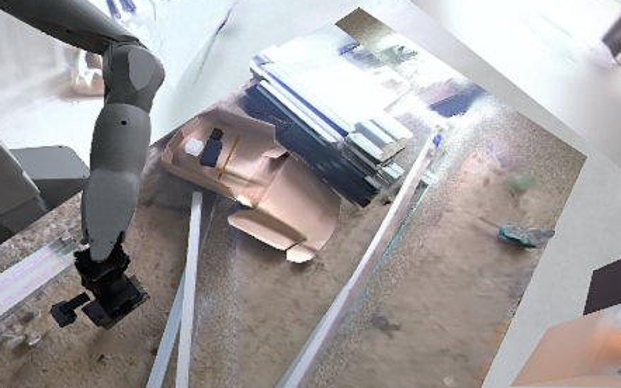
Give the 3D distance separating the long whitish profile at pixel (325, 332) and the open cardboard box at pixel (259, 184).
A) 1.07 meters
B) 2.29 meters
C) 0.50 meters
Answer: C
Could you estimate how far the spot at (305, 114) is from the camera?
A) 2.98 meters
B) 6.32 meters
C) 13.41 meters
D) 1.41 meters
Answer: D
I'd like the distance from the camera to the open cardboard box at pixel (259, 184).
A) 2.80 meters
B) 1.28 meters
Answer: B
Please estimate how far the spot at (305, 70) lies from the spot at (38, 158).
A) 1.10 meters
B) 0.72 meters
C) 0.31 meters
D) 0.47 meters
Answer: A
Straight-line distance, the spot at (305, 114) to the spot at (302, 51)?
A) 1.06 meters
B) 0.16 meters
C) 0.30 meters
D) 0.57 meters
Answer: C
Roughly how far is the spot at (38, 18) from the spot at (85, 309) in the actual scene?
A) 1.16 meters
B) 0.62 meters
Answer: B
